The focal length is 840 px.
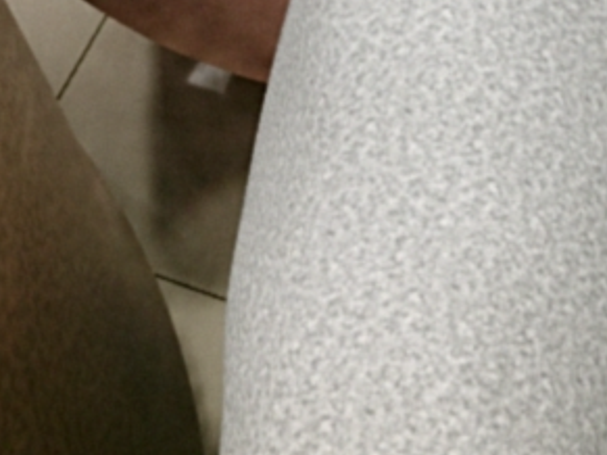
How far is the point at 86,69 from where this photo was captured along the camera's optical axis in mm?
667

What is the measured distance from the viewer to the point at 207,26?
45.3 centimetres

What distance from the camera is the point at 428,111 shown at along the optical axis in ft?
0.42

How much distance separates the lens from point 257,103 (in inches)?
24.62

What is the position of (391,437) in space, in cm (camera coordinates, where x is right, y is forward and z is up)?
(1.1, 10.2, -2.6)

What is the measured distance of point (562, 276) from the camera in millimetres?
118

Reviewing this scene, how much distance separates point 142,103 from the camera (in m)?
0.65

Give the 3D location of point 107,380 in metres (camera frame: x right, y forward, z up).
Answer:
(-0.062, 0.274, -0.049)

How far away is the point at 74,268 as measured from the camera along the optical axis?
0.27 metres

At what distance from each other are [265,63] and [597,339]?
0.40m

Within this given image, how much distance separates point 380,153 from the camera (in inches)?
5.04

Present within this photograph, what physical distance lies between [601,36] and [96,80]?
564 mm

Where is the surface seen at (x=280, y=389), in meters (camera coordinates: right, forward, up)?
(-0.003, 0.118, -0.023)

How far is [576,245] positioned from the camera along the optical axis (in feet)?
0.40
